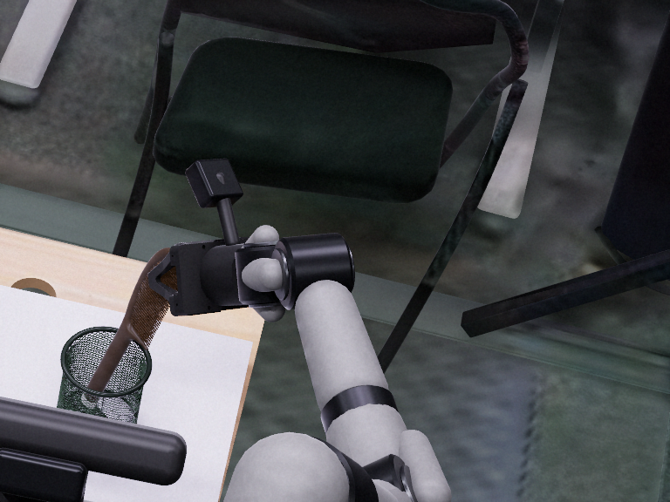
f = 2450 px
- For the black chair near 265,96 and the black mesh cup near 66,396, how much farther from the camera is the first? Give it in feet. Just the number.
= 2.2
- closest to cam between pixel 169,30 and pixel 315,298?
= pixel 315,298
- What's the camera's distance to pixel 427,136? Give it in feet. Just the number.
= 10.3
